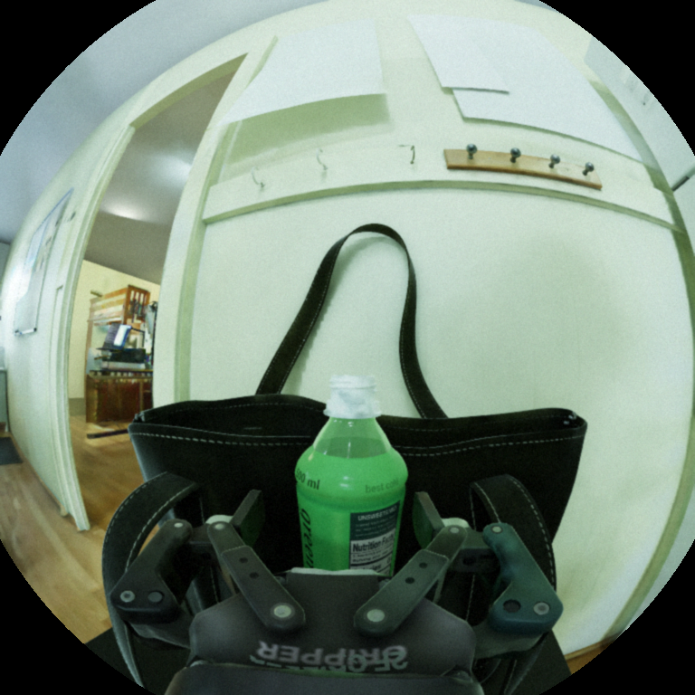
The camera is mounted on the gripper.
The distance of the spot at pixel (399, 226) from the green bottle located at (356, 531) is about 407 millimeters.
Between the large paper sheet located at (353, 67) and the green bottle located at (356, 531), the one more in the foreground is the green bottle.
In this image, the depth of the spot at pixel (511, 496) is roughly 136 millimeters.
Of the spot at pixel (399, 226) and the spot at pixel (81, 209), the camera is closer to the spot at pixel (399, 226).
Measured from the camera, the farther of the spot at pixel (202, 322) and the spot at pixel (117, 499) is the spot at pixel (117, 499).
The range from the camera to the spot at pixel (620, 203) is 280 millimeters.
